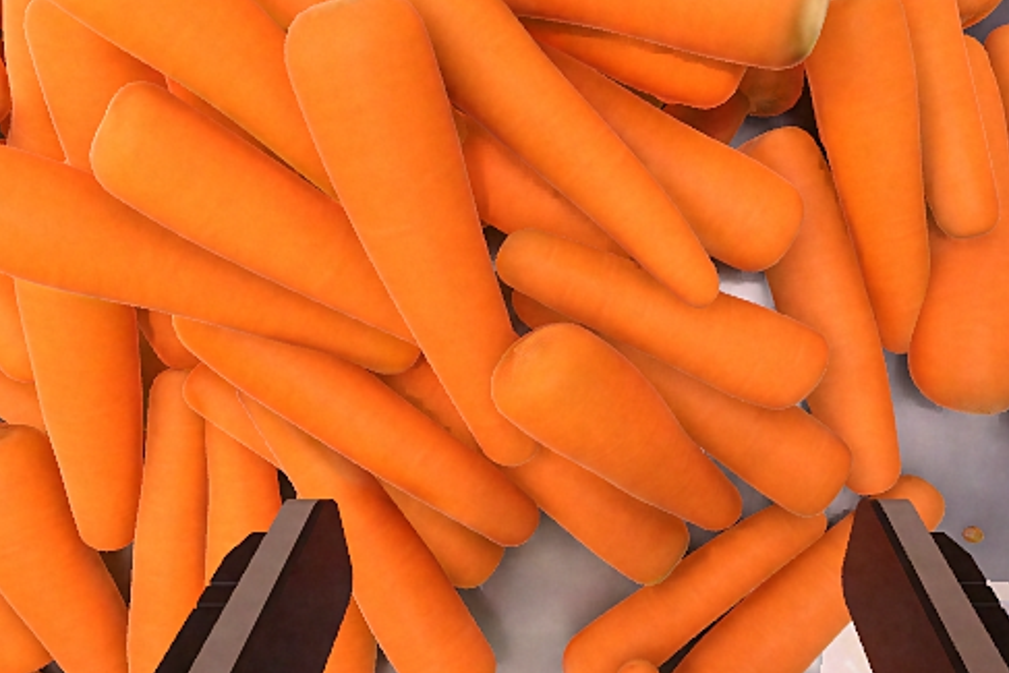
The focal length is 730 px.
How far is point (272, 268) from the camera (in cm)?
27.3
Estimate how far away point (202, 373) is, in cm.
33.2
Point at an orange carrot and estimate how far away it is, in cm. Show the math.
Location: (266, 375)
Edges: (336, 451), (380, 381)
Size in the image = sqrt((380 - 336)**2 + (451 - 381)**2) = 83 px
Physical size ~ 3.6 cm
Depth = focal length * physical size / size in the image = 730 * 3.6 / 83 = 31.7 cm
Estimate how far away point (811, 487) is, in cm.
32.2
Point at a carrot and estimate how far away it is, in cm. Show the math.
Location: (498, 61)
Edges: (509, 150), (577, 91)
Size in the image = sqrt((577 - 509)**2 + (150 - 91)**2) = 90 px
Physical size ~ 3.2 cm
Depth = focal length * physical size / size in the image = 730 * 3.2 / 90 = 26.0 cm
